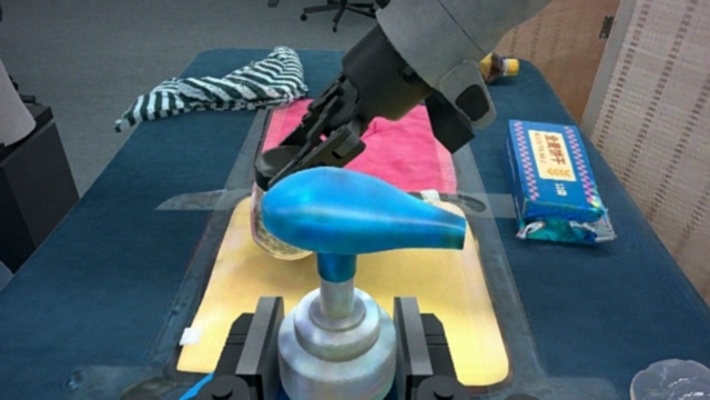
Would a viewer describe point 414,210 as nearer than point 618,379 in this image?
Yes

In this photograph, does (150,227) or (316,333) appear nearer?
(316,333)

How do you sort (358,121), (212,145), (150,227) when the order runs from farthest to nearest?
(212,145) → (150,227) → (358,121)

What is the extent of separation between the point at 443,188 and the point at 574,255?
0.601ft

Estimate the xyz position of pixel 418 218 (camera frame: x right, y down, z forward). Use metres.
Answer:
(0.015, 0.004, 0.122)

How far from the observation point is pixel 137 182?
2.232ft

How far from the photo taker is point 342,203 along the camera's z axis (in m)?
0.12

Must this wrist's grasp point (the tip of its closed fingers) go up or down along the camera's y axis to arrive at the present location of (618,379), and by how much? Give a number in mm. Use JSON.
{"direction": "down", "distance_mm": 116}

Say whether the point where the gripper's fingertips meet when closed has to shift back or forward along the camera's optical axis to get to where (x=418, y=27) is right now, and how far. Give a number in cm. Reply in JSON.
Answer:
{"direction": "forward", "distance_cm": 22.6}

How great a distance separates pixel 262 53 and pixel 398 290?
758 millimetres

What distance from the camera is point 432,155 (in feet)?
2.50

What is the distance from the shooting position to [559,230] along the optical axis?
1.956ft

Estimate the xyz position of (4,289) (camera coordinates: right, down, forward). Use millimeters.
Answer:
(-350, 89, 513)

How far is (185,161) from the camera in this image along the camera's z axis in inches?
28.71

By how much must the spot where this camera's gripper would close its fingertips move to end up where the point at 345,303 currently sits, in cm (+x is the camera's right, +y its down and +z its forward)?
(0.3, -1.2, -1.8)

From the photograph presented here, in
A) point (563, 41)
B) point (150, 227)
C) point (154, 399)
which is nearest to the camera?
point (154, 399)

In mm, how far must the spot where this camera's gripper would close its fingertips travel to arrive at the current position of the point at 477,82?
307

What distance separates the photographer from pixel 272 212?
0.403ft

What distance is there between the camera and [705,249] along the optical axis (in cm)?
91.8

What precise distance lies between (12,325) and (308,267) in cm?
28.1

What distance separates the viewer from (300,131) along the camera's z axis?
0.51 metres

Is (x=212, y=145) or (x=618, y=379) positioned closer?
(x=618, y=379)

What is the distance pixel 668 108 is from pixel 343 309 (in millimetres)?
938

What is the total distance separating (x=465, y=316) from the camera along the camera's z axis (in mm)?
499

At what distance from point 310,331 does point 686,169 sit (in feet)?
3.15

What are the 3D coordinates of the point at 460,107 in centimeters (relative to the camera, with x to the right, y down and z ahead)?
(8.8, -7.7, 42.7)

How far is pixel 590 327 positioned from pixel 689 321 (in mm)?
103
